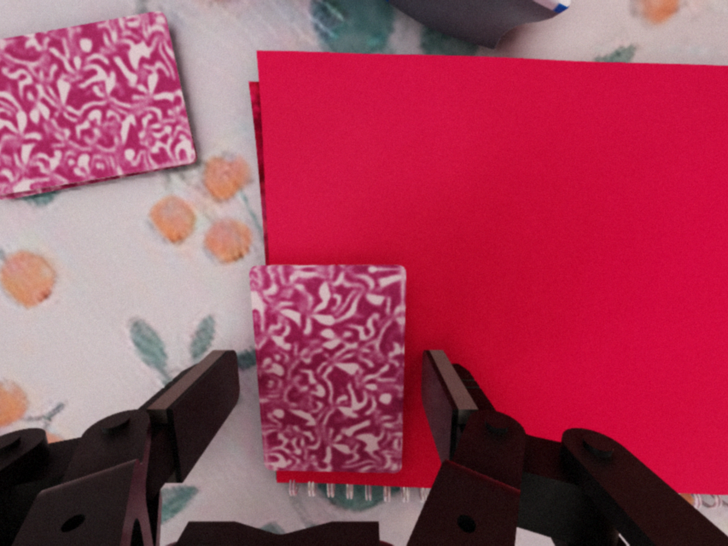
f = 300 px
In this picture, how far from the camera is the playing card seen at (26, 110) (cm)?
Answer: 11.9 cm from the camera.
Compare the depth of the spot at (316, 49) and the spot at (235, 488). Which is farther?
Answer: It would be the spot at (235, 488).
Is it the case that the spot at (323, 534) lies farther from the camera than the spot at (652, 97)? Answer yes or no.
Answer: no
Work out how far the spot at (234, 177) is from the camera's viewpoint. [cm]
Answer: I'd say 12.6 cm.
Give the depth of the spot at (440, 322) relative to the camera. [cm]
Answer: Close to 11.5 cm.
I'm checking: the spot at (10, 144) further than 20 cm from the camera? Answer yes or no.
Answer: no
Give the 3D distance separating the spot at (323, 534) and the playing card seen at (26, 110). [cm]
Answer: They're about 18.1 cm apart.
